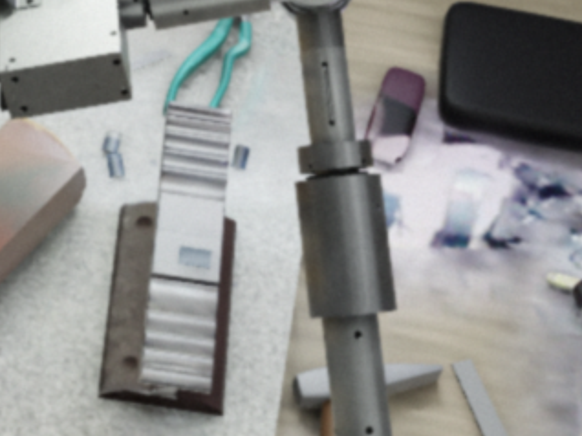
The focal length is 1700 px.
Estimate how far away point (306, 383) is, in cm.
139.5
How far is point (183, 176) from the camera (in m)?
1.373
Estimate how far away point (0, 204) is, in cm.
138.7
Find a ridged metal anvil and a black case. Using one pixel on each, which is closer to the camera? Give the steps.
Ridged metal anvil: at (178, 306), depth ≈ 130.0 cm
Black case: at (575, 92), depth ≈ 159.0 cm
Compare the depths: 130.0 < 159.0
Closer to the camera: ridged metal anvil
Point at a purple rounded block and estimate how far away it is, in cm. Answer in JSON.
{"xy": [398, 98], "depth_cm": 159.0}
